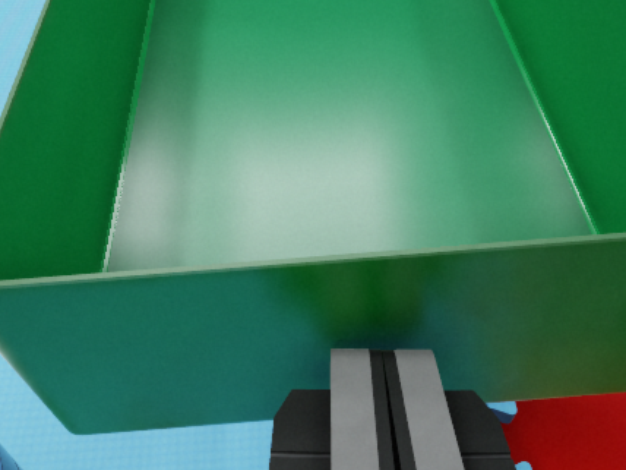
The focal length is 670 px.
**Question:** i need the depth for the green tray at (565, 182)
**Answer:** 5.7 inches

**Question:** Is the gap between the fingertips and the point at (470, 240) smaller than 5 inches? (Y/N)
**Answer:** Y

**Question:** In the gripper frame, what is the left/right and up/down move toward the green tray at (565, 182)?
**Answer:** right: 1.8 inches, up: 0.2 inches

